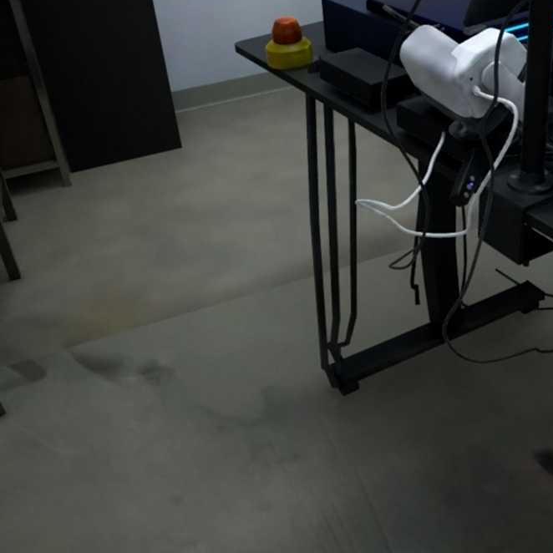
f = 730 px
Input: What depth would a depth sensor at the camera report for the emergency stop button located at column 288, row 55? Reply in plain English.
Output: Approximately 1.31 m.
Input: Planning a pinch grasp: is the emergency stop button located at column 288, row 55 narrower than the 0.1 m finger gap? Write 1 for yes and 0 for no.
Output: 1
